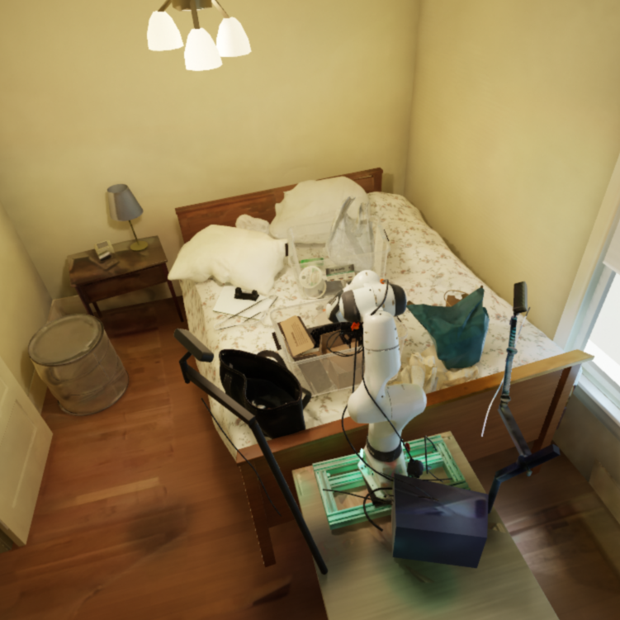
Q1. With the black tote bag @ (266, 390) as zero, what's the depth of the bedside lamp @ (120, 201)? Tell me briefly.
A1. The gap is 1.28 m.

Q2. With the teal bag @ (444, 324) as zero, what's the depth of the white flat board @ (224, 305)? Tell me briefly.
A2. The gap is 0.53 m.

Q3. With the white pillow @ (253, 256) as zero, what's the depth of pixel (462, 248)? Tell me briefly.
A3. The gap is 0.54 m.

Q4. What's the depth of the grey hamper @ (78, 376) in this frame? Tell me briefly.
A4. Roughly 2.90 m.

